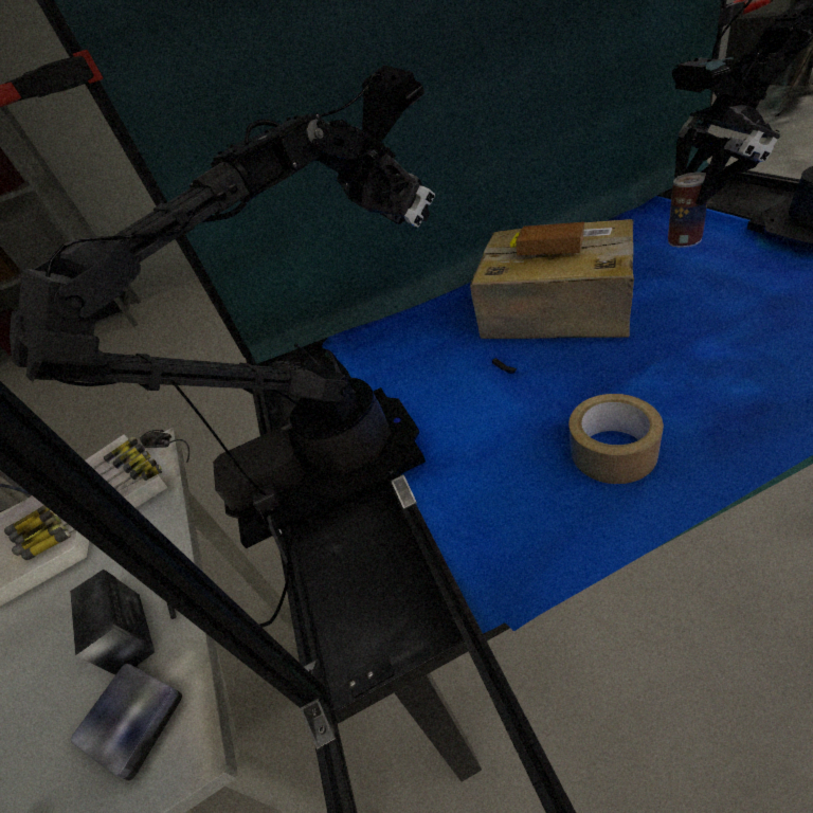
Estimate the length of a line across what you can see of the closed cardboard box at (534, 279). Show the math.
Physical size ≈ 25.1 cm
Endpoints: (472, 280), (633, 278)
Apparent size = √((633 − 472)² + (280 − 278)²) = 161 px
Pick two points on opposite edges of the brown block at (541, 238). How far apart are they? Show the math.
Physical size ≈ 10.8 cm
Endpoints: (515, 240), (583, 237)
Apparent size = √((583 − 515)² + (240 − 237)²) = 68 px
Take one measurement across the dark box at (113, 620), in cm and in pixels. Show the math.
Physical size ≈ 8.6 cm
Endpoints: (73, 631), (143, 612)
Apparent size = √((143 − 73)² + (631 − 612)²) = 73 px
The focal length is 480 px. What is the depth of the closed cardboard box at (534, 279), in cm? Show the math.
Distance = focal length × physical size ÷ apparent size = 480 × 25.1 ÷ 161 = 74.8 cm
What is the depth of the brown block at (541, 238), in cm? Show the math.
Distance = focal length × physical size ÷ apparent size = 480 × 10.8 ÷ 68 = 76.2 cm
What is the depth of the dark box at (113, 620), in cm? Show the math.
Distance = focal length × physical size ÷ apparent size = 480 × 8.6 ÷ 73 = 56.5 cm
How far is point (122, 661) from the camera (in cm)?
57.2
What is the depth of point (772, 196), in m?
1.012
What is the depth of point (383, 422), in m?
0.684
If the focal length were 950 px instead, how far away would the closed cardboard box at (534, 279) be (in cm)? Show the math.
Distance = focal length × physical size ÷ apparent size = 950 × 25.1 ÷ 161 = 148.1 cm
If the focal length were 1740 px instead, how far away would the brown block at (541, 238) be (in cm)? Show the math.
Distance = focal length × physical size ÷ apparent size = 1740 × 10.8 ÷ 68 = 276.4 cm
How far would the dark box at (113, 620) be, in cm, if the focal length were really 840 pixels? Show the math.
Distance = focal length × physical size ÷ apparent size = 840 × 8.6 ÷ 73 = 99.0 cm
